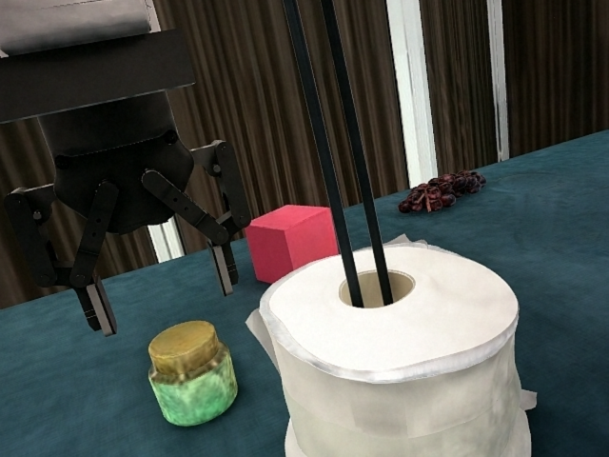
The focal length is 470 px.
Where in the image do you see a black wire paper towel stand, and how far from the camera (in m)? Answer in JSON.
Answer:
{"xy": [310, 103], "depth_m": 0.208}

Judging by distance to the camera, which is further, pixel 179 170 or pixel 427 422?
pixel 179 170

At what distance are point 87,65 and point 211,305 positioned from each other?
0.34 meters

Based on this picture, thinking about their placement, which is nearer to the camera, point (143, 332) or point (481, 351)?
point (481, 351)

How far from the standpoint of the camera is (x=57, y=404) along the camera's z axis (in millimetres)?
385

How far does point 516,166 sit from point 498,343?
0.70m

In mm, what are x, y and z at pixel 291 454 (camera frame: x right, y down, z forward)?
(-7, 120, 249)

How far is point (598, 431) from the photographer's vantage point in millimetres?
255

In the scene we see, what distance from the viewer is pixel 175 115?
89.6cm

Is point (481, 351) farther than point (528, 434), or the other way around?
point (528, 434)

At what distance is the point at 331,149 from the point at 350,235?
430 mm

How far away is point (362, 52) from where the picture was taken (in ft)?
3.29

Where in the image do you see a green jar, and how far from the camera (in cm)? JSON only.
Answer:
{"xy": [200, 387], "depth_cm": 31.4}

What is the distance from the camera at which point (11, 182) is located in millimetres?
773

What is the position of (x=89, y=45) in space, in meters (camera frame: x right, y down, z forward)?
(-0.095, -0.081, 0.208)

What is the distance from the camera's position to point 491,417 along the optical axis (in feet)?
0.67

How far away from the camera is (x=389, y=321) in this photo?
8.32 inches

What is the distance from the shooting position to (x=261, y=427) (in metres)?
0.31

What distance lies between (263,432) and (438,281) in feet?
0.51
